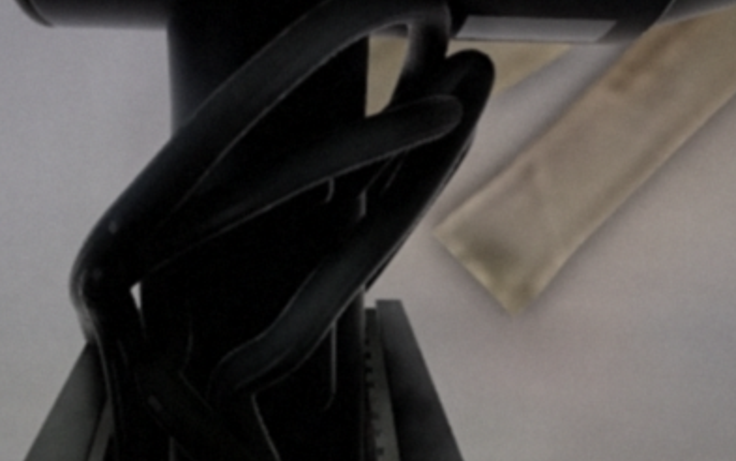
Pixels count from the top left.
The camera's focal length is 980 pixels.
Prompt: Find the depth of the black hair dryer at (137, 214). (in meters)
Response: 0.120 meters

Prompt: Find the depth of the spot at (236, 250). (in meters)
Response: 0.145 meters

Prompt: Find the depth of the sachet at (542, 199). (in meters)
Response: 0.379 meters

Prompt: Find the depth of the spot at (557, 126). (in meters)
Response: 0.384 meters

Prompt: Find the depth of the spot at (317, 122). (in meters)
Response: 0.146 meters

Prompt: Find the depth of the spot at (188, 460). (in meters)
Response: 0.152 meters

